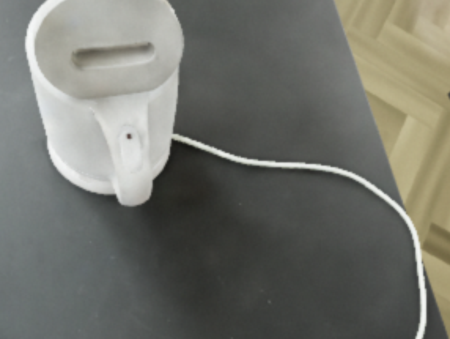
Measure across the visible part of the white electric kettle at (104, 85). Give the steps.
True size ≈ 12.0 cm
Edges: (31, 76), (177, 94)
Size in pixels = √((177 - 31)² + (94 - 76)²) = 147 px
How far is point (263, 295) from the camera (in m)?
0.585
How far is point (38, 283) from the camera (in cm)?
52.7
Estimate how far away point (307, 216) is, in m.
0.629
